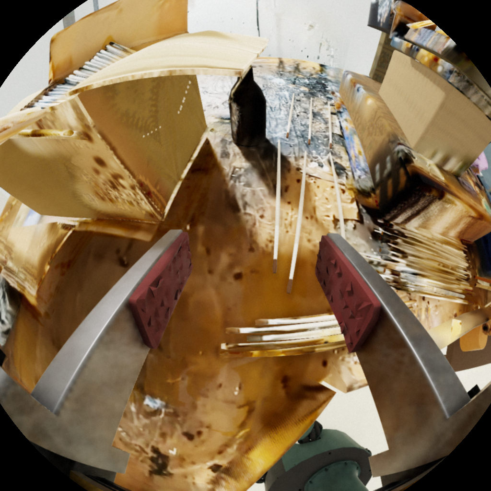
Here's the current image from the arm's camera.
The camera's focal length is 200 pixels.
### how far left right up down to get on the paint brushes seen at <276, 328>
A rough figure will do.
1 inch right; 4 inches down.

### offset fingertips→the black bottle seen at <249, 122>, gripper frame, all three axes
A rough figure will do.
0 inches left; 3 inches up; 8 inches forward.

### vertical offset of the spot at pixel <193, 124> from the tool axis in the gripper's frame? A rough figure will do.
3 inches up.

### depth of the paint brushes seen at <276, 328>
A rough figure will do.
6 inches.

